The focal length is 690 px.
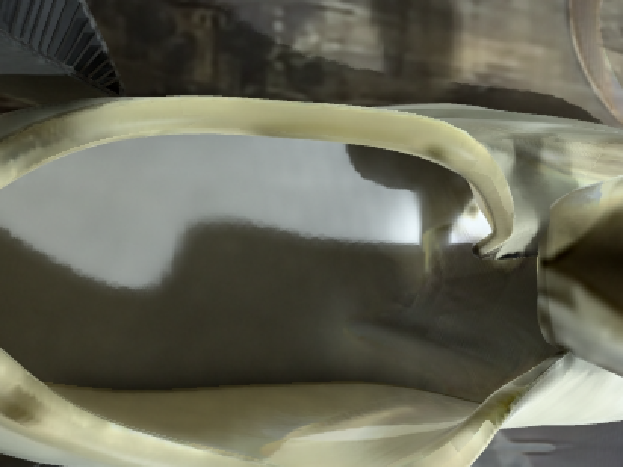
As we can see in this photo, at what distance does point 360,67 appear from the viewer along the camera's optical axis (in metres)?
0.259

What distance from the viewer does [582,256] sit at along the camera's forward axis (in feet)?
0.589

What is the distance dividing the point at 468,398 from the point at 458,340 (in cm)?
1.9

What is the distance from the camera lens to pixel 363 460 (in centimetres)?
14.3

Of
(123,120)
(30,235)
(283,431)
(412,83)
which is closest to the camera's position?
(123,120)

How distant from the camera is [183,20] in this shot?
0.249m

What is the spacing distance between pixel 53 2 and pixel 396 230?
0.121m

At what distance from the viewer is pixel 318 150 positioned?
0.224 metres

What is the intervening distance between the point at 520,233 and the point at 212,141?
9.8 cm

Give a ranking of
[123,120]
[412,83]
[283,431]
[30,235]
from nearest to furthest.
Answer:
1. [123,120]
2. [283,431]
3. [30,235]
4. [412,83]

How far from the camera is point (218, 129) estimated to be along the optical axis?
14.8cm

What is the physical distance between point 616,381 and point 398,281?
7.3 centimetres

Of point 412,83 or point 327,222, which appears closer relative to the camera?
point 327,222

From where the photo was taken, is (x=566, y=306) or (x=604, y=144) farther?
(x=604, y=144)

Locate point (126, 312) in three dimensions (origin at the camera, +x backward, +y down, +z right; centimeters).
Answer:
(-20.8, 2.3, -5.4)

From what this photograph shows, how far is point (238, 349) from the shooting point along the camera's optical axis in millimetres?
210

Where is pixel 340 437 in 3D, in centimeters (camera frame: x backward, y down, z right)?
(-16.4, 4.9, 0.7)

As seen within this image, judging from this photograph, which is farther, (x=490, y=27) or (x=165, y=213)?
(x=490, y=27)

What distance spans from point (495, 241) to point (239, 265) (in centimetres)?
8.2

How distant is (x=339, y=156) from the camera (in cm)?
22.5

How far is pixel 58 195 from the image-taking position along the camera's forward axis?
211 mm

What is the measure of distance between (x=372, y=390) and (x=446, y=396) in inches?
1.08

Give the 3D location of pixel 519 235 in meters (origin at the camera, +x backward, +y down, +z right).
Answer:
(-0.180, 0.000, 0.055)
